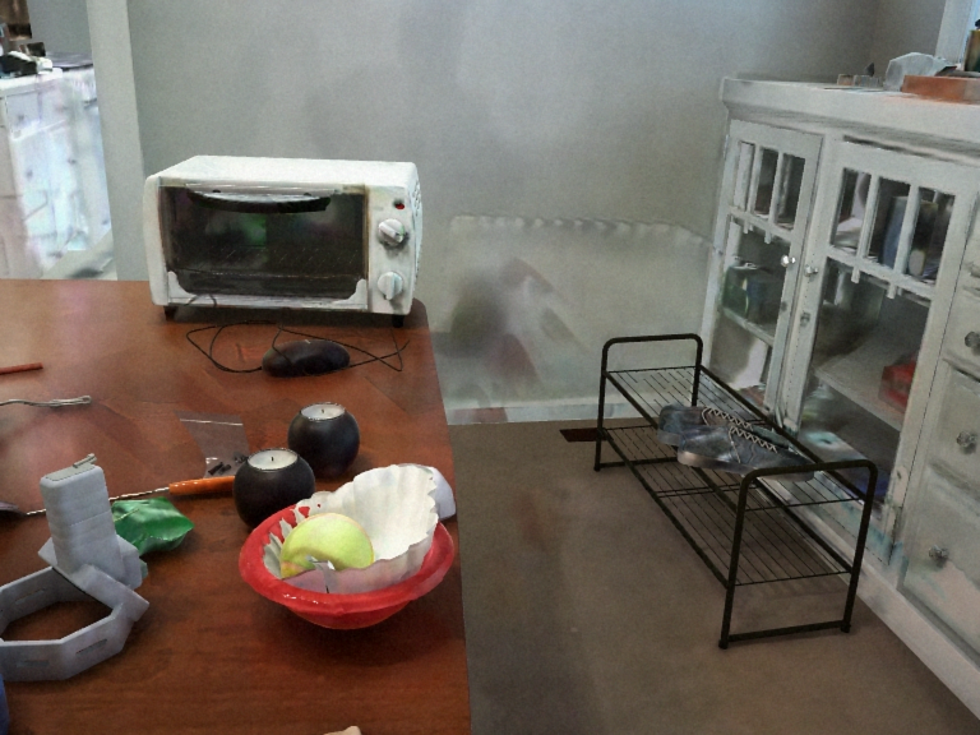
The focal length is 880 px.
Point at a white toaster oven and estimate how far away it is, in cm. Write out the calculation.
Position in the image: (192, 246)
Edges: (143, 237), (422, 244)
Size in pixels = sqrt((422 - 143)^2 + (244 - 237)^2) = 279 px
Physical size: about 37.5 cm
Depth = focal length * physical size / size in pixels = 880 * 37.5 / 279 = 118.3 cm
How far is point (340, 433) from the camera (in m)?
0.797
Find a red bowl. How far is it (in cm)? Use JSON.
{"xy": [259, 577], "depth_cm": 58.0}
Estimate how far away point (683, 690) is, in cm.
167.9
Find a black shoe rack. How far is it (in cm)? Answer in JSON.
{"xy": [722, 645], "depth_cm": 179.2}
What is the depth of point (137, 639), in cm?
59.1
